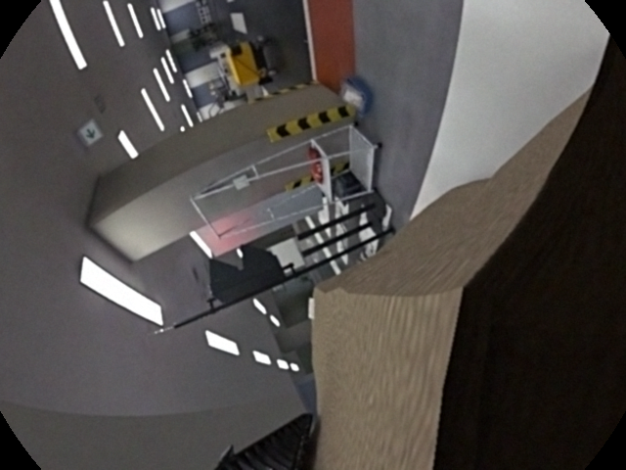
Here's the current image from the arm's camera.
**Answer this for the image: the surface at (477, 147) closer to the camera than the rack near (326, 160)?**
Yes

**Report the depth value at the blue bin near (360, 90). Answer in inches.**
64.0

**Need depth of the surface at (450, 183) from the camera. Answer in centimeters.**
34.1

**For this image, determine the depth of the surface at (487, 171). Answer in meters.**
0.260

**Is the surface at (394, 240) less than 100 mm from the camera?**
No

